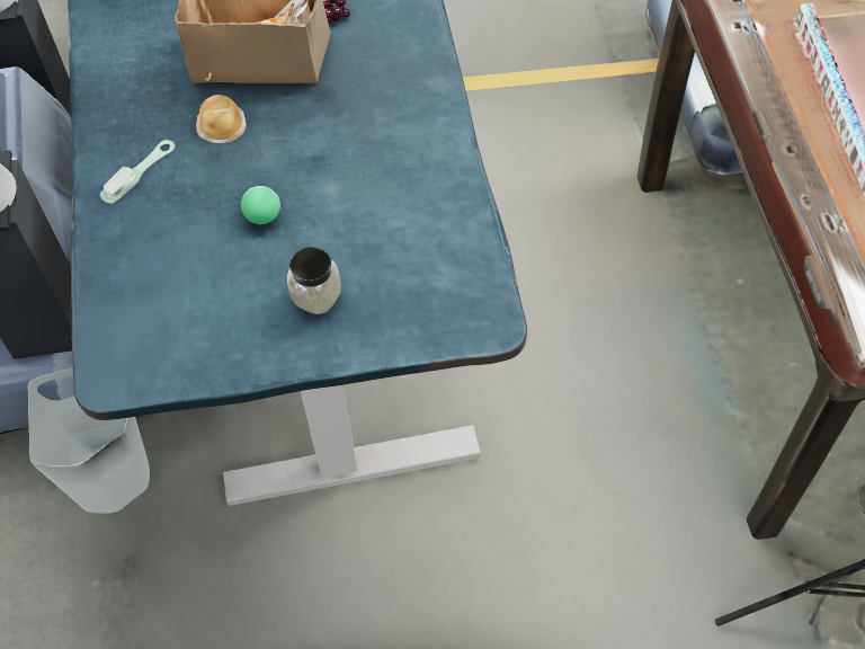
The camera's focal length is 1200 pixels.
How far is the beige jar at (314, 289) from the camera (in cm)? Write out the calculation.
Real span ≈ 8.0 cm
Endpoints: (290, 294), (339, 284)
Apparent span = √((339 − 290)² + (294 − 284)²) = 50 px
Depth = focal length × real span / apparent span = 1200 × 8.0 / 50 = 192.0 cm
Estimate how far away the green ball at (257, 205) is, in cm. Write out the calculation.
Real span ≈ 6.5 cm
Endpoints: (241, 205), (280, 205)
Apparent span = 280 − 241 = 39 px
Depth = focal length × real span / apparent span = 1200 × 6.5 / 39 = 200.0 cm
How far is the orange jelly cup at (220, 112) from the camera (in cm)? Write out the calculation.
Real span ≈ 8.5 cm
Endpoints: (220, 94), (220, 143)
Apparent span = 143 − 94 = 49 px
Depth = focal length × real span / apparent span = 1200 × 8.5 / 49 = 208.2 cm
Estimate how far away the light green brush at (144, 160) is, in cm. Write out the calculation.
Real span ≈ 16.4 cm
Endpoints: (102, 200), (168, 139)
Apparent span = √((168 − 102)² + (200 − 139)²) = 90 px
Depth = focal length × real span / apparent span = 1200 × 16.4 / 90 = 218.7 cm
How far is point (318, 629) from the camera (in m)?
2.443
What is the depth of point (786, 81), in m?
2.196
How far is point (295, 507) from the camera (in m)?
2.581
